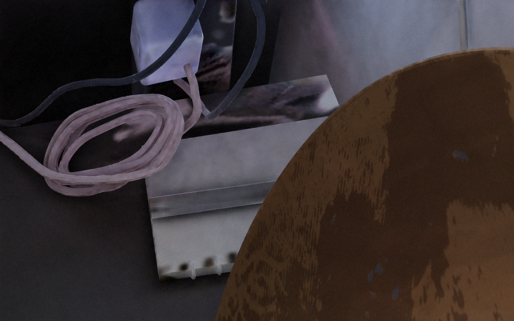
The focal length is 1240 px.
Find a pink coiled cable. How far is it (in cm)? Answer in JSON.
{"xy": [72, 129], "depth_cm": 61.1}
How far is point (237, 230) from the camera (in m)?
0.598
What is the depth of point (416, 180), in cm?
38.6
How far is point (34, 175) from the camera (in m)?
0.619
